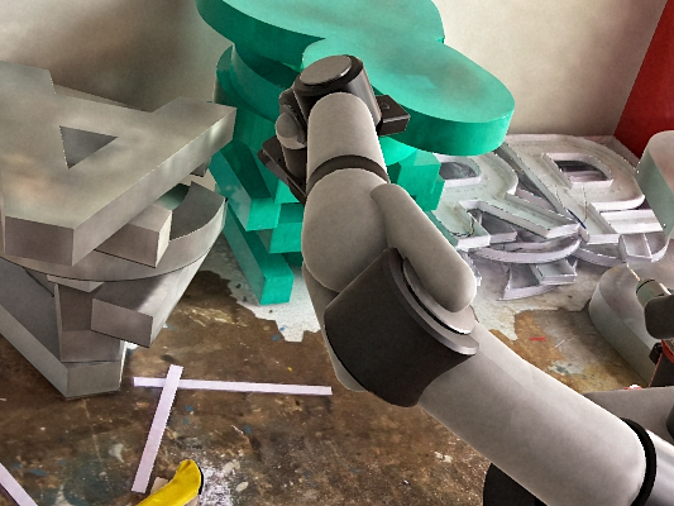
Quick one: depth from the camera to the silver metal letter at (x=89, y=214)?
1.096 m
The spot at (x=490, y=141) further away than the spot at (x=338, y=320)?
yes
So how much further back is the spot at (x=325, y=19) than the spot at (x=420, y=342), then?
0.812 m
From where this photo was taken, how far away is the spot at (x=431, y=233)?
0.649 m
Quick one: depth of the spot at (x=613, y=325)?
1.596 m
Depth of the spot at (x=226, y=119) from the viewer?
1.342 m
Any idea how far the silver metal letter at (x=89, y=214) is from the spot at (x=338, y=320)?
0.537 m
